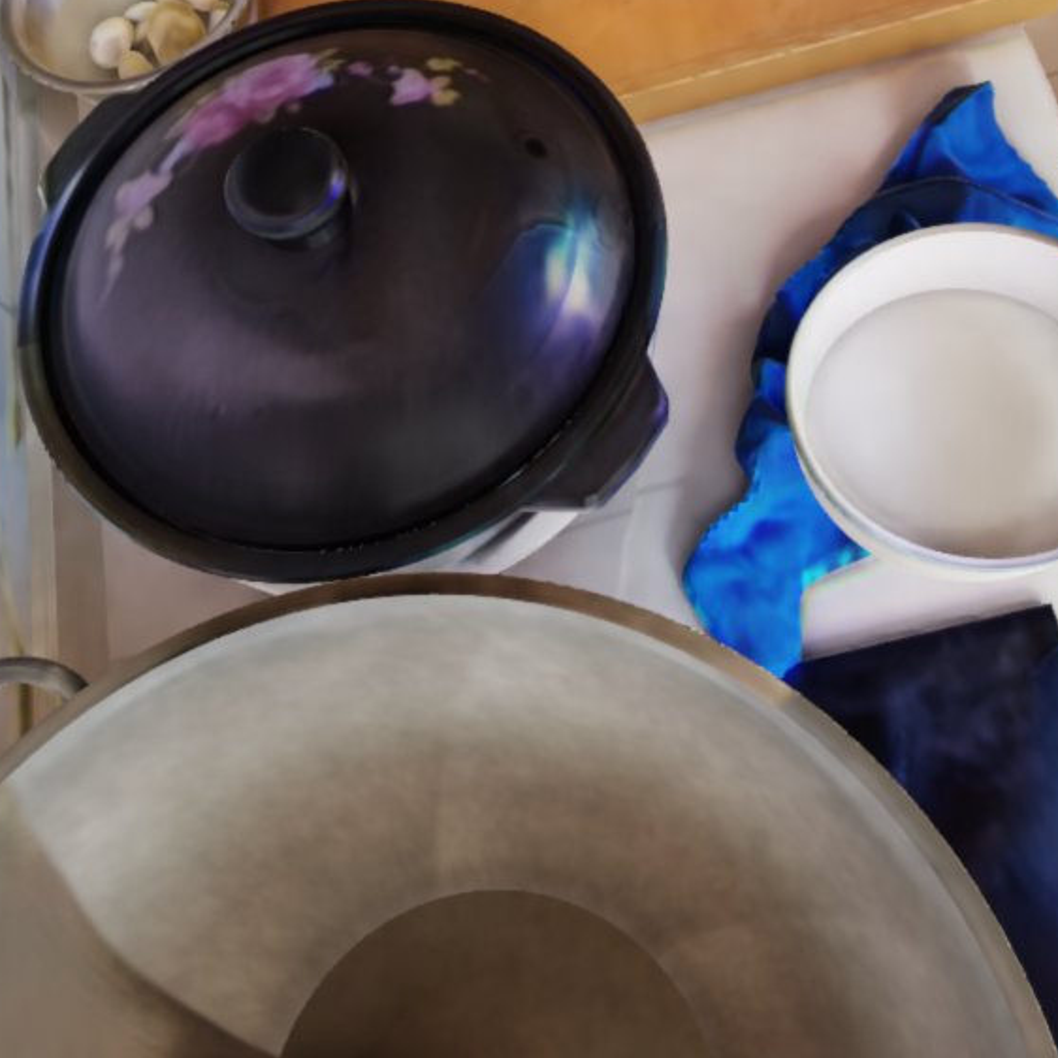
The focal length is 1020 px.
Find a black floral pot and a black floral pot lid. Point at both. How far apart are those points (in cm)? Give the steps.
Black floral pot: pixel (539, 501), depth ≈ 39.0 cm
Black floral pot lid: pixel (277, 352), depth ≈ 38.5 cm
Gap across the image ≈ 11.3 cm
Depth gap = 39.0 - 38.5 = 0.5 cm
Straight-line distance = √(gap across the image² + depth gap²) = √(11.3² + 0.5²) = 11.3 cm
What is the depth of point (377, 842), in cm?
38.0
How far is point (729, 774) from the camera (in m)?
0.322
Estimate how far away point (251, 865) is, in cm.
36.8
